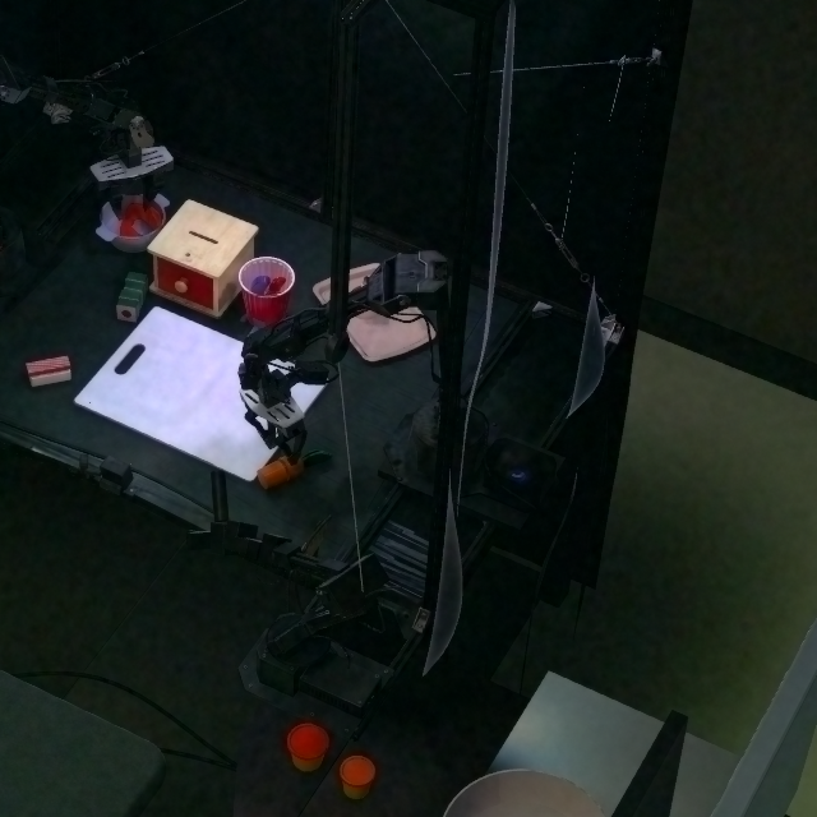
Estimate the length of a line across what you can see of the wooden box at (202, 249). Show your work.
Actual size: about 18.2 cm
Edge pixels: (181, 303), (218, 210)
Apparent size = sqrt((218 - 181)^2 + (303 - 210)^2) = 100 px
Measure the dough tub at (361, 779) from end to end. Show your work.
Actual size: about 7.3 cm
Edge pixels: (357, 755), (357, 800)
Apparent size = 800 - 755 = 45 px
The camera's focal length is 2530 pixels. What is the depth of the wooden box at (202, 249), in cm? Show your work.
Depth = focal length * actual size / apparent size = 2530 * 18.2 / 100 = 460.5 cm
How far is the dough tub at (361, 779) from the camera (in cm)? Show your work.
Depth = focal length * actual size / apparent size = 2530 * 7.3 / 45 = 410.4 cm
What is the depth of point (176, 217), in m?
4.600
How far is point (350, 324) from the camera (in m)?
4.590
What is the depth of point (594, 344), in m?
4.163
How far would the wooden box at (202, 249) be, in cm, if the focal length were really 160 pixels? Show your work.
Depth = focal length * actual size / apparent size = 160 * 18.2 / 100 = 29.1 cm
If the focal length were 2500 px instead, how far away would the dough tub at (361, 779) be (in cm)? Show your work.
Depth = focal length * actual size / apparent size = 2500 * 7.3 / 45 = 405.6 cm
